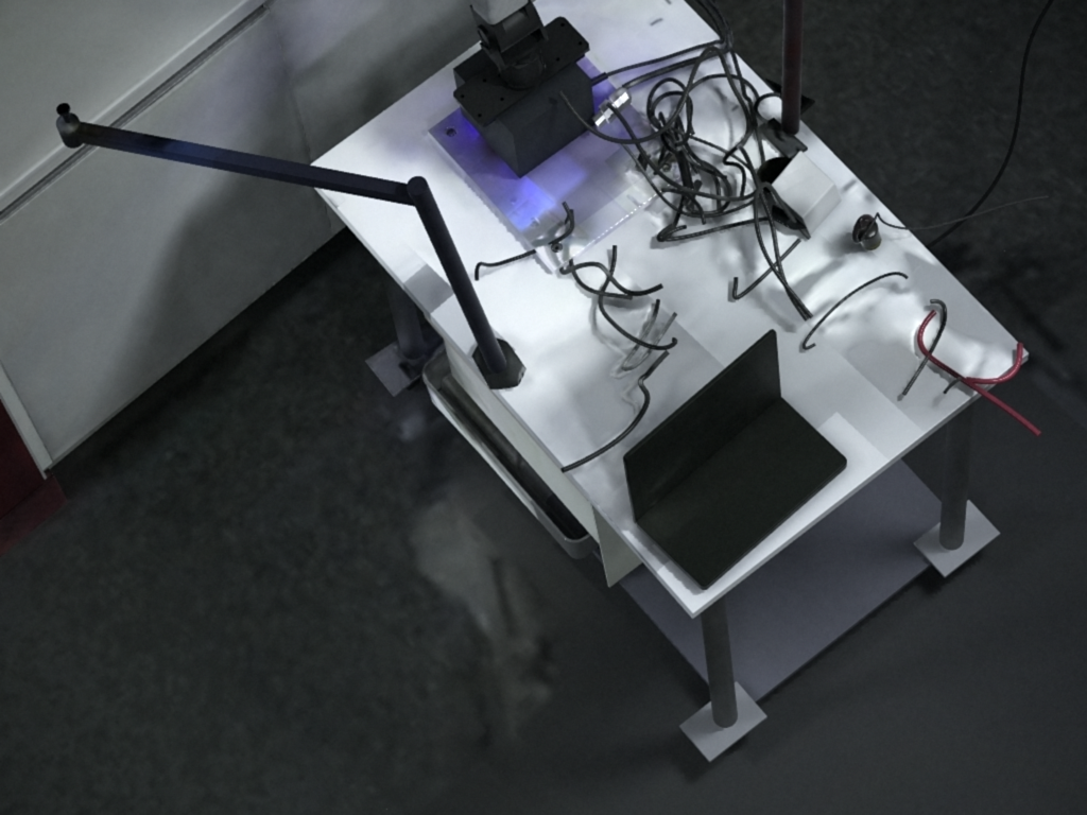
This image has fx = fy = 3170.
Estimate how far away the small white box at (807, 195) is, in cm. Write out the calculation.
Physical span: about 9.3 cm
Endpoints: (782, 171), (828, 214)
Span in the image = sqrt((828 - 782)^2 + (214 - 171)^2) = 63 px
Distance = focal length * physical span / span in the image = 3170 * 9.3 / 63 = 468.0 cm
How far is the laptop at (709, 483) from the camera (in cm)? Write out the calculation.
Physical span: about 27.5 cm
Endpoints: (647, 537), (796, 410)
Span in the image = sqrt((796 - 647)^2 + (537 - 410)^2) = 196 px
Distance = focal length * physical span / span in the image = 3170 * 27.5 / 196 = 444.8 cm
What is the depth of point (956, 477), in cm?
474.1
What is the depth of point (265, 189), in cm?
500.2
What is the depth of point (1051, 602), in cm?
505.4
